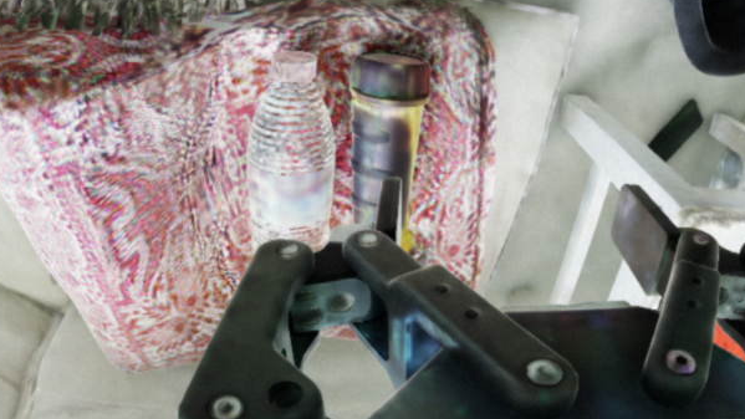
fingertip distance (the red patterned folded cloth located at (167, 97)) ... 0.221 meters
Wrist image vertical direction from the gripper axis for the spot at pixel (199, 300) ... down
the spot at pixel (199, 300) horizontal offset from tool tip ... left by 0.221 meters
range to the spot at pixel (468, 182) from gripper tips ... 0.225 meters
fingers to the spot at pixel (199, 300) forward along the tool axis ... 0.152 meters
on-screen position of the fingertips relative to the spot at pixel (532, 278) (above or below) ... above
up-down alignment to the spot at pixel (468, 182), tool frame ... down by 0.089 meters
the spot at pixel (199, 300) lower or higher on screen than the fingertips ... lower
